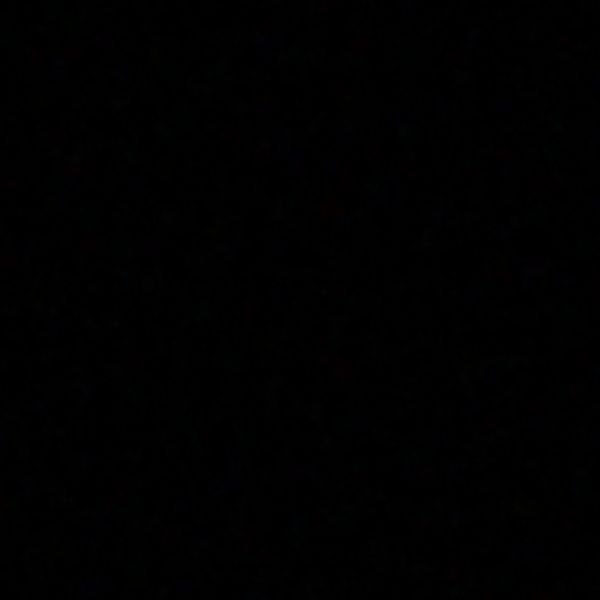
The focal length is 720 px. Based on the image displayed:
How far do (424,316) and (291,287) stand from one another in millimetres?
58

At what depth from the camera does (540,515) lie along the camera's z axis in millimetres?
406

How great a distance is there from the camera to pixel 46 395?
13.84 inches

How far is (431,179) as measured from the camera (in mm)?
260

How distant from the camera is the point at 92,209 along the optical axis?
275 mm

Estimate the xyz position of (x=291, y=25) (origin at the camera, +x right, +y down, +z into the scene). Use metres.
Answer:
(-0.003, -0.083, 0.226)

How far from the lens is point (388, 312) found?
304 millimetres

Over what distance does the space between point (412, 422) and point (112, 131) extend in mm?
197

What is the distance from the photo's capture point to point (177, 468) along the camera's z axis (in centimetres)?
38.9

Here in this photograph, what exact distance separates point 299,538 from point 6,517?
18.2cm

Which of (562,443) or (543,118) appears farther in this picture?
(562,443)

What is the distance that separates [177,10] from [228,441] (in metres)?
0.218

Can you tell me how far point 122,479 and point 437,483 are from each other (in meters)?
0.177

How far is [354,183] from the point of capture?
0.861 ft

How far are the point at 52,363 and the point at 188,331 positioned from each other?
0.236 ft

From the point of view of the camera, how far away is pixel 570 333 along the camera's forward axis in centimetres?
30.8

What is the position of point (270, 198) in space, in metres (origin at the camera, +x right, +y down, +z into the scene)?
(-0.011, -0.037, 0.268)

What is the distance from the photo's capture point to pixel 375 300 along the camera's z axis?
300 mm

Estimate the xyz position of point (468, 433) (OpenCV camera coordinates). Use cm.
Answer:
(8.4, 6.8, 35.8)
